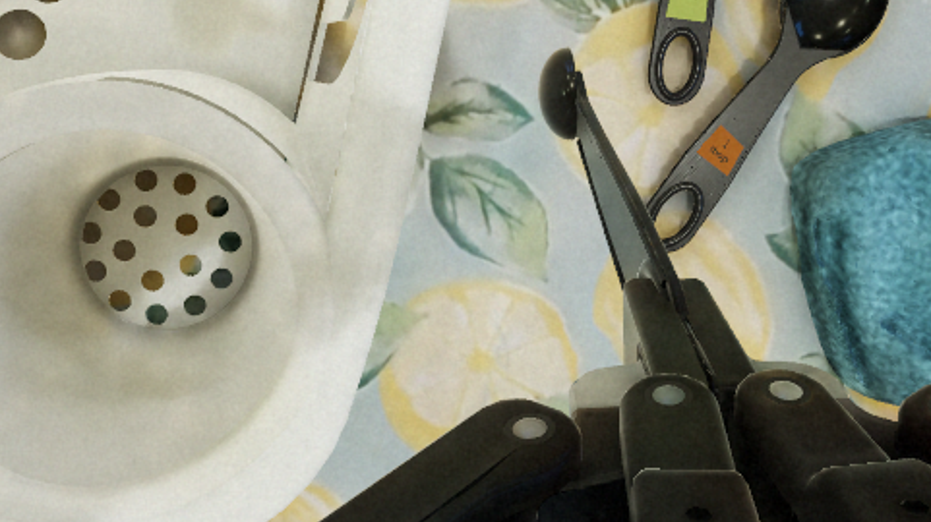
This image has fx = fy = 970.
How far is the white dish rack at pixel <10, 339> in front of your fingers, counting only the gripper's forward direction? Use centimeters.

11.1

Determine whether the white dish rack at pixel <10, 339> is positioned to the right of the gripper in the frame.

no

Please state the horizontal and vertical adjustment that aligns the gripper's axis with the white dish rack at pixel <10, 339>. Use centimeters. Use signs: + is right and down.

-17.0, 5.7

